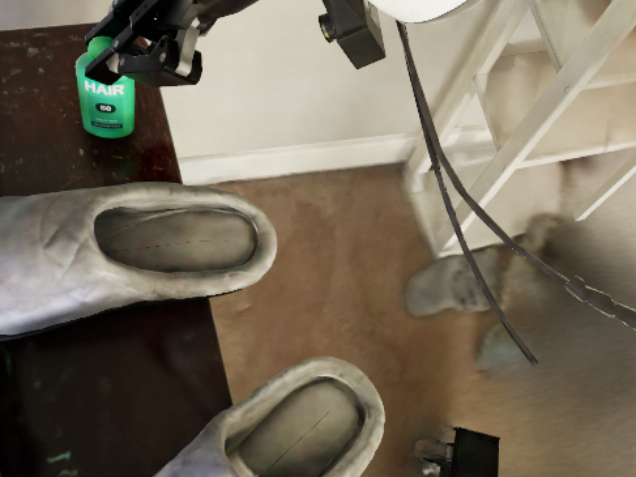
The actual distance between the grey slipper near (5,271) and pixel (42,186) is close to 12 cm.
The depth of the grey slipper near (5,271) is 50 cm.
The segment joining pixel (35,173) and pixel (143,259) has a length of 12 cm.
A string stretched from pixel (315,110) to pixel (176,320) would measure 86 cm.
